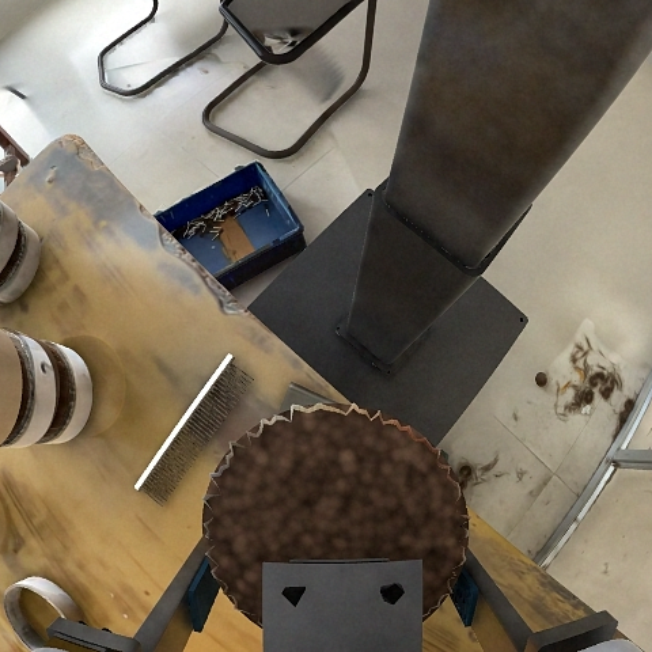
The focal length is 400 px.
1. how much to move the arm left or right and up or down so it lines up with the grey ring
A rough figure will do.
Just 0.33 metres left and 0.19 metres down.
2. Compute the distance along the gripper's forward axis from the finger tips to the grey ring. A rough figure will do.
Approx. 0.11 metres.
